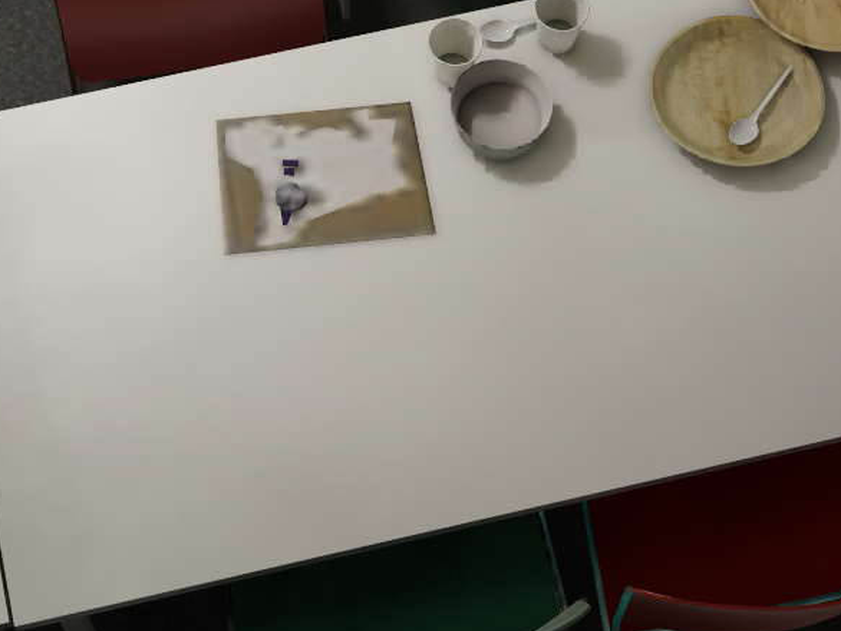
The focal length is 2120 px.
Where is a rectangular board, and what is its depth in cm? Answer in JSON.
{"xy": [378, 175], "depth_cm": 301.2}
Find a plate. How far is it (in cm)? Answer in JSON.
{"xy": [701, 59], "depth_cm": 307.9}
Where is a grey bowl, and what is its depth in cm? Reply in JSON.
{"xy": [495, 118], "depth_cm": 304.4}
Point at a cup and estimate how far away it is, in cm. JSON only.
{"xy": [558, 25], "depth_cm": 310.4}
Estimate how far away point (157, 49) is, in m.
3.47
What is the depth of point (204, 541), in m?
2.80
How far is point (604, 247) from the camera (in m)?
2.96
